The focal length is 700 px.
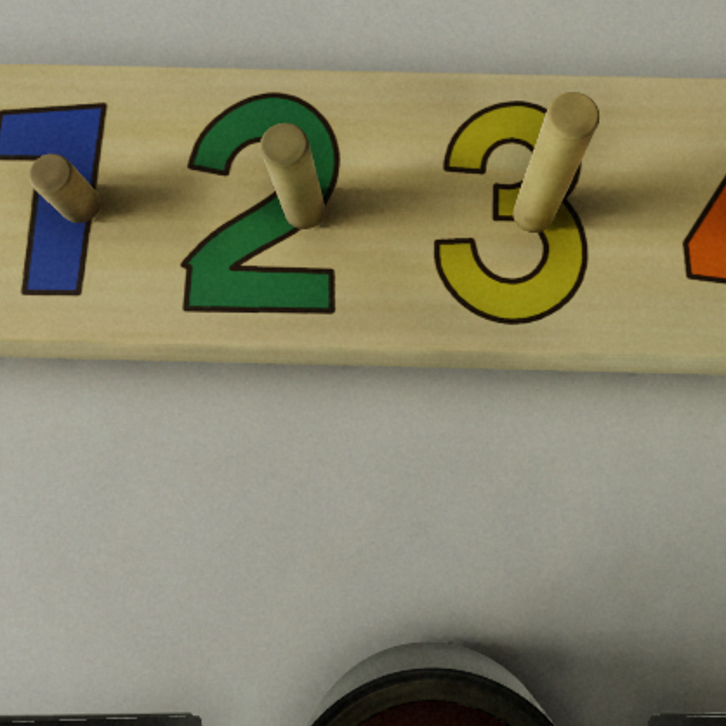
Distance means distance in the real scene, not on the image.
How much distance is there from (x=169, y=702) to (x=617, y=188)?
0.122 meters

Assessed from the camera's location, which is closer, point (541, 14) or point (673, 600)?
point (673, 600)

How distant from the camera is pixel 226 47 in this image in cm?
15.4

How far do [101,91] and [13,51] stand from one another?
35 millimetres

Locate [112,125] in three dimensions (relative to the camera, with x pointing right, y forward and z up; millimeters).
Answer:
(-46, 136, 44)

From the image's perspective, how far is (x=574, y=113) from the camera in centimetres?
9.7

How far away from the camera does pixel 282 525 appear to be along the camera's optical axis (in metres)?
0.128

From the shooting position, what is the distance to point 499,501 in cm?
12.7

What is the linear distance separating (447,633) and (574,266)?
69mm

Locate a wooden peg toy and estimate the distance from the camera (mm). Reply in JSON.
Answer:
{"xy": [447, 238], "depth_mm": 126}

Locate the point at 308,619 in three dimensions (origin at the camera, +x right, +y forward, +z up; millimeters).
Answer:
(-10, 124, -46)

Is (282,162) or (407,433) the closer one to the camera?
(282,162)

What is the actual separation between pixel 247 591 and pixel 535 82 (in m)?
0.108

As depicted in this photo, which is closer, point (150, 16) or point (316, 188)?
point (316, 188)

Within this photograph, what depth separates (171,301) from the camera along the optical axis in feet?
0.414

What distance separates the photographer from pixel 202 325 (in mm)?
125

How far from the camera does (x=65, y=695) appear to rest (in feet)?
0.405

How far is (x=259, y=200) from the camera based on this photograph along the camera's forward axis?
0.130 meters
